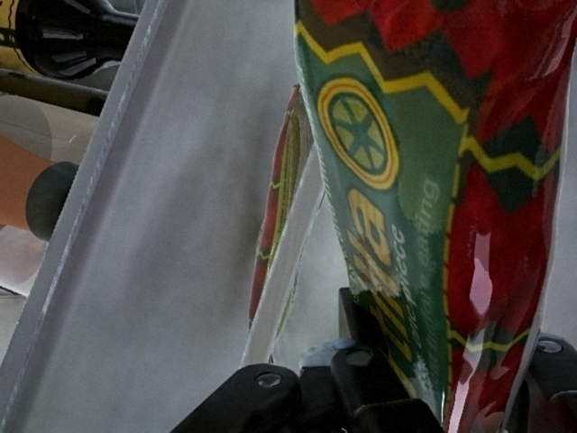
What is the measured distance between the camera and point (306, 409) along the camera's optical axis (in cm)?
11.2

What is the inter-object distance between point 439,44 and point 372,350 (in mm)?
67

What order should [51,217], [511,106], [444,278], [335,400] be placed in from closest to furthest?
[511,106] < [444,278] < [335,400] < [51,217]

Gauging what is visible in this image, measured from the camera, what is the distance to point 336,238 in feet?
1.308

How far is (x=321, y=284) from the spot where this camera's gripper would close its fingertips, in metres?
0.233

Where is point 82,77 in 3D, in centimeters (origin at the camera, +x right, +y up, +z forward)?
(-13.3, 9.0, 38.8)

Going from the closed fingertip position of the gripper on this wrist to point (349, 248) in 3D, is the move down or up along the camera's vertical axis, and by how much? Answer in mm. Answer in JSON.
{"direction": "up", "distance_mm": 21}

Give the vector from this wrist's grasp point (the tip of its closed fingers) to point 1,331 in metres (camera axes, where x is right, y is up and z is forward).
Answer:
(-0.209, -0.043, 0.207)

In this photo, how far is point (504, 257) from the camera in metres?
0.083

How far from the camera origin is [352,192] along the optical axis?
11.2cm

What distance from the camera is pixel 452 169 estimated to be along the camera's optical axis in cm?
7.9

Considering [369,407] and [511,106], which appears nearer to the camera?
[511,106]

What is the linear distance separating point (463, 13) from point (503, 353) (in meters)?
0.056

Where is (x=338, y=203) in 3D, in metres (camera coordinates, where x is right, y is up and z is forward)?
(0.010, 0.003, 0.123)

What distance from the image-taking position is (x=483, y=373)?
0.341ft

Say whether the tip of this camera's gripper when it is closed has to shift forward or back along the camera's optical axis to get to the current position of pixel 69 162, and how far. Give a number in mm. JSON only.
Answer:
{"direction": "forward", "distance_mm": 112}

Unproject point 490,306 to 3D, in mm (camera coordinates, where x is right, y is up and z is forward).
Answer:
(30, -13, 90)

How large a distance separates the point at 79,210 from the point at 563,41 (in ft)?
0.635

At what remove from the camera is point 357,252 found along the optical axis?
128 mm

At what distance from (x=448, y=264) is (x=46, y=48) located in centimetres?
33.6

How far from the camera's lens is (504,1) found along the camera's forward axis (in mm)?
68

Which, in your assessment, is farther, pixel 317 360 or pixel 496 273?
pixel 317 360

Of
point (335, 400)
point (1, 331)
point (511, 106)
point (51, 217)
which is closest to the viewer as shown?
point (511, 106)

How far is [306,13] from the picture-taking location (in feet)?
0.327

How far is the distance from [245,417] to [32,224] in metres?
0.199

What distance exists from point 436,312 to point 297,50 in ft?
0.170
